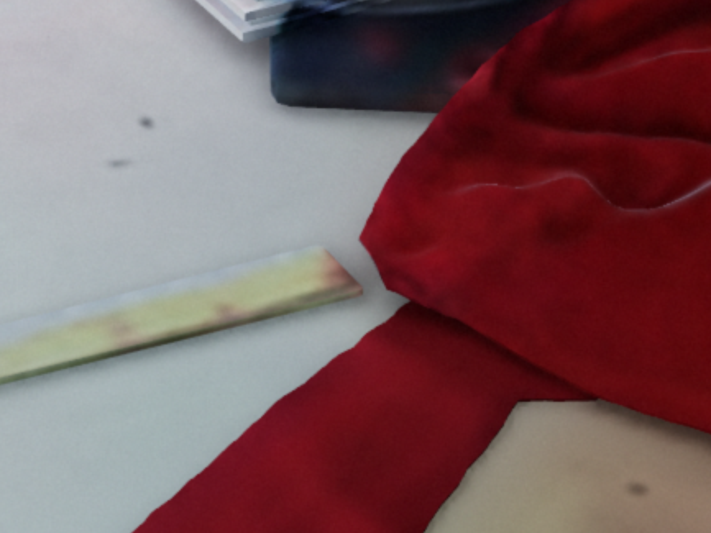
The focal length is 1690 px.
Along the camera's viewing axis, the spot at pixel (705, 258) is 28.3 inches out.
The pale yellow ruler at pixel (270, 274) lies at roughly 28.7 inches from the camera.
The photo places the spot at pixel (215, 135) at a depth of 32.1 inches.
